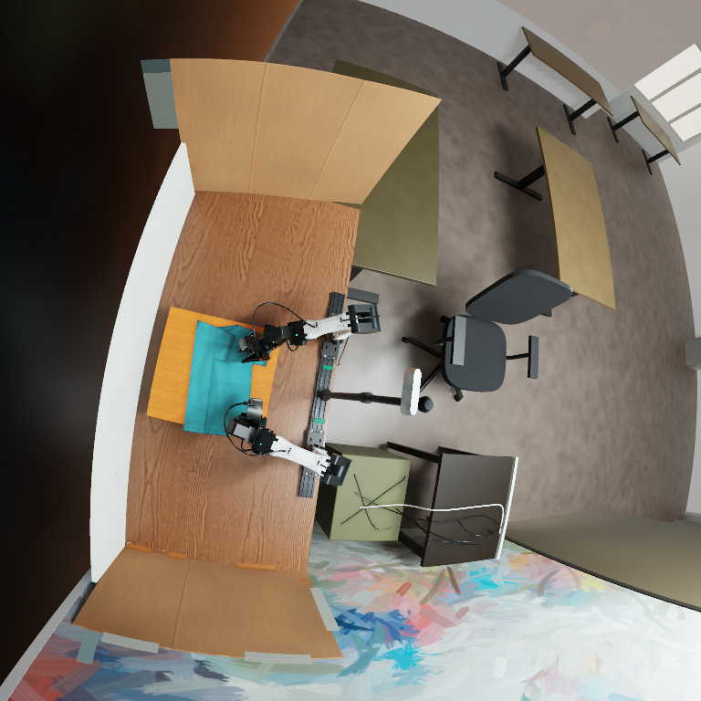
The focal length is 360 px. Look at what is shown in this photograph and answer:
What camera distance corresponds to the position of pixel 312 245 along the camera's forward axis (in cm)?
158.7

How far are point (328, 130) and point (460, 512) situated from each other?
1.829 meters

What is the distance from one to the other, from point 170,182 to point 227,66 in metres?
0.487

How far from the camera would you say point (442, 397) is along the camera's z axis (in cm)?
253.2

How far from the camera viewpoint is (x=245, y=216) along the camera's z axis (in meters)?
1.506

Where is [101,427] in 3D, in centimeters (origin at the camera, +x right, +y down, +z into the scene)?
(-78.4, 24.3, 91.9)

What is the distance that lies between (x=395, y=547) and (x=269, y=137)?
2.206 m

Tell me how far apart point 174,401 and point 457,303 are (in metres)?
2.148

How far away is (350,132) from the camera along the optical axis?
3.656ft

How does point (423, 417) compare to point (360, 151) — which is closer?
point (360, 151)

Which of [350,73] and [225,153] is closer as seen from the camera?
[225,153]

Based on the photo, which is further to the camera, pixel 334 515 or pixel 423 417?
pixel 423 417

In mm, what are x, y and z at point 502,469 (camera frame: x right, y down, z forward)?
(833, 653, 1765)

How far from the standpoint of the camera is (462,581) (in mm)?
1464

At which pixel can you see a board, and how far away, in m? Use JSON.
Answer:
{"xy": [167, 375], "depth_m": 1.248}

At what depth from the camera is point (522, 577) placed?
148.6cm

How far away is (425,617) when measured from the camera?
111.8 centimetres

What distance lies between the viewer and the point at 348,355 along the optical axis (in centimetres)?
235.5
